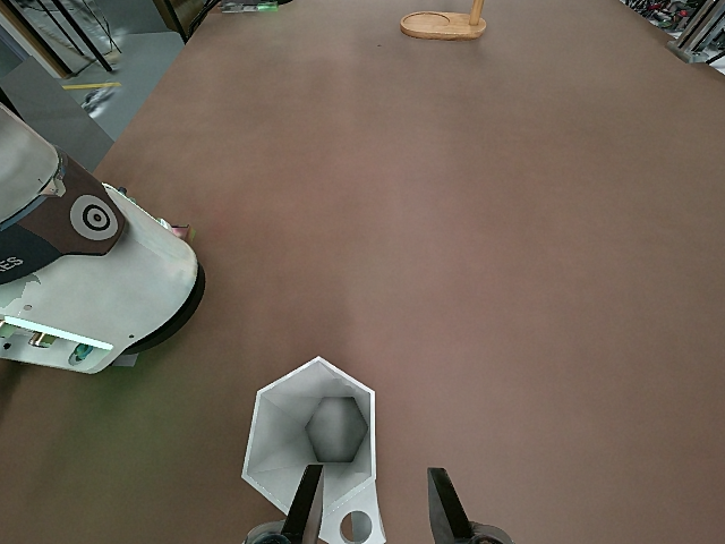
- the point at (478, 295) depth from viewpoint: 0.308m
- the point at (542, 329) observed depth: 0.283m
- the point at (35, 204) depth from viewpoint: 0.178m
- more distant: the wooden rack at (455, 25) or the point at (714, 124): the wooden rack at (455, 25)
